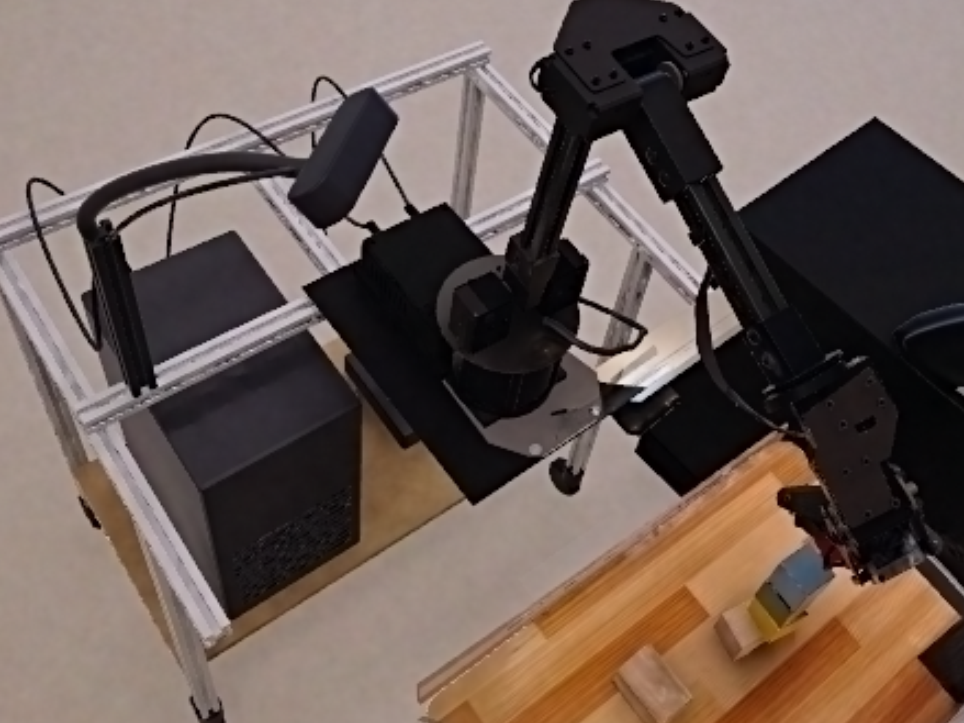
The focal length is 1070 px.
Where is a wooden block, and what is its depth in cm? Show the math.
Location: (646, 680)
Endpoints: (628, 661), (674, 718)
Span in pixels = √((674 − 628)² + (718 − 661)²) = 73 px
Real span ≈ 5.0 cm
Depth = focal length × real span ÷ span in pixels = 1070 × 5.0 ÷ 73 = 73.3 cm
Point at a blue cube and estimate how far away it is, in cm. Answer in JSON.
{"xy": [804, 585], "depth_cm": 74.8}
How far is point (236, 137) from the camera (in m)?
1.049
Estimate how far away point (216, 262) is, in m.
1.068
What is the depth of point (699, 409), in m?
1.384
